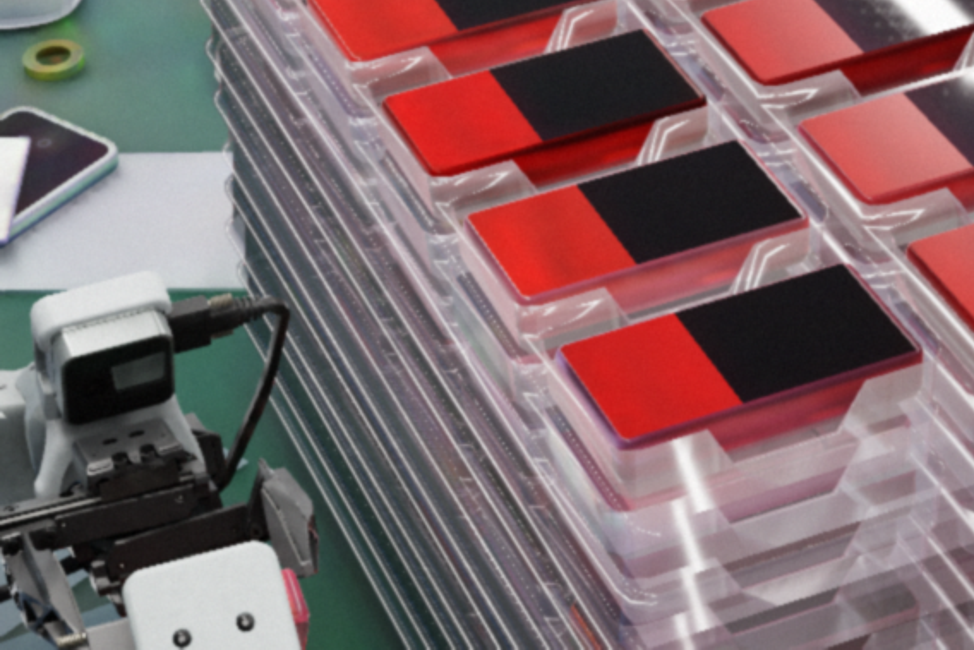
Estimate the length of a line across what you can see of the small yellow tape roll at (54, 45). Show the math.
Actual size: about 3.3 cm
Opposite edges: (22, 60), (85, 60)
Size in the image = 85 - 22 = 63 px
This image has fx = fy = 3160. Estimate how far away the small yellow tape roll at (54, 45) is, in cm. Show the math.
Distance = focal length * actual size / size in the image = 3160 * 3.3 / 63 = 165.5 cm
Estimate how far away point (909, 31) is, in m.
1.223
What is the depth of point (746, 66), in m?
1.210
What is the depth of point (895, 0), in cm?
124.2
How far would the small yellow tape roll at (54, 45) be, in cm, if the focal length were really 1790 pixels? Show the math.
Distance = focal length * actual size / size in the image = 1790 * 3.3 / 63 = 93.8 cm
